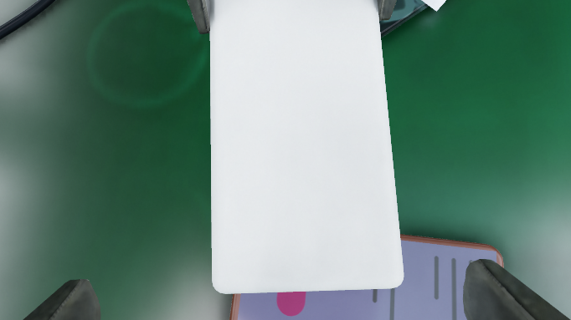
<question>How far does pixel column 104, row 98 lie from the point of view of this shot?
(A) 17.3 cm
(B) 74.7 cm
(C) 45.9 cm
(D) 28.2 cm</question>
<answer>D</answer>
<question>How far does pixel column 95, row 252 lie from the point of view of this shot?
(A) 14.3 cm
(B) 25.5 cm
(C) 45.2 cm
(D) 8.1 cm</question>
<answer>B</answer>
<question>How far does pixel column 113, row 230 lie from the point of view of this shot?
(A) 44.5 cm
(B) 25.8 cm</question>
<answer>B</answer>
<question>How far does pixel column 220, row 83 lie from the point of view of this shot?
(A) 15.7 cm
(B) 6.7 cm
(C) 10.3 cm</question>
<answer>A</answer>
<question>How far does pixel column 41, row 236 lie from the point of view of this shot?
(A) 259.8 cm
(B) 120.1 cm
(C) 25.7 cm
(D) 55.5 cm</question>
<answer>C</answer>
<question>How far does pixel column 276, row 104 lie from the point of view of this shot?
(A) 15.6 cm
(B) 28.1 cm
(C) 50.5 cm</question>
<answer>A</answer>
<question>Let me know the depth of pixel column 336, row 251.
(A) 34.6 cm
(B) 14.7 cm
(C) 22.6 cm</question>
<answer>B</answer>
